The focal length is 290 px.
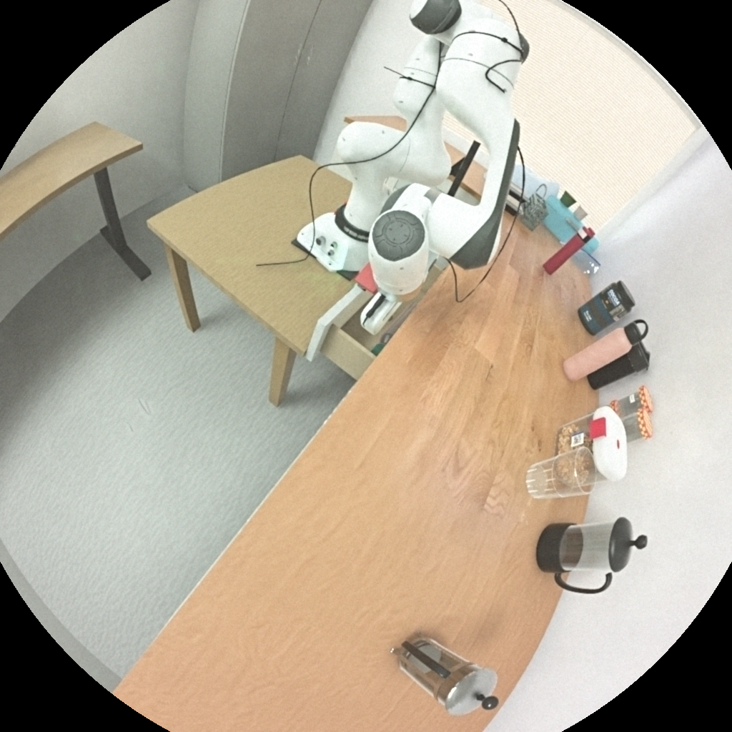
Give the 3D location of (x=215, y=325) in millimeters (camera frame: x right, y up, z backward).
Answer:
(-689, 185, -1177)

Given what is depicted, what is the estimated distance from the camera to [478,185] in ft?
3.635

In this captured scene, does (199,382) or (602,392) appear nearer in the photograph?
(602,392)

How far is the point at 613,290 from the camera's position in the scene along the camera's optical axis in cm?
72.7

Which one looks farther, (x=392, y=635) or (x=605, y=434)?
(x=605, y=434)

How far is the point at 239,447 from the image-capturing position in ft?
3.308

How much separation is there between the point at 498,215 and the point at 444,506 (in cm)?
44.3

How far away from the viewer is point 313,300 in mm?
667

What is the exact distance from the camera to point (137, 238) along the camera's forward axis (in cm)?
119.4

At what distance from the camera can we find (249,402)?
3.599ft

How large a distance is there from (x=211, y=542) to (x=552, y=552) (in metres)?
1.061

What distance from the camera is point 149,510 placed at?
76.4 cm

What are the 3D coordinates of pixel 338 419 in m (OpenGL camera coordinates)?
(-0.040, -0.077, -0.406)

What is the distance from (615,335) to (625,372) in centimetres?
18.2

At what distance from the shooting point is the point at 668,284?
577mm

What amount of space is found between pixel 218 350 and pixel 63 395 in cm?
82.6

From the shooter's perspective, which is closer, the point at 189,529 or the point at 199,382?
the point at 189,529

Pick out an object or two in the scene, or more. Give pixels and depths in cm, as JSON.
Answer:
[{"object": "coffee maker", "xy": [580, 541], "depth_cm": 33.8}, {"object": "pink water bottle", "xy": [621, 345], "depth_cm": 51.0}, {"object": "protein powder tub", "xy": [596, 312], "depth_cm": 80.5}, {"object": "clear drinking glass", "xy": [561, 481], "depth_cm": 38.7}, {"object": "small glass french press", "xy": [413, 659], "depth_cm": 23.2}]
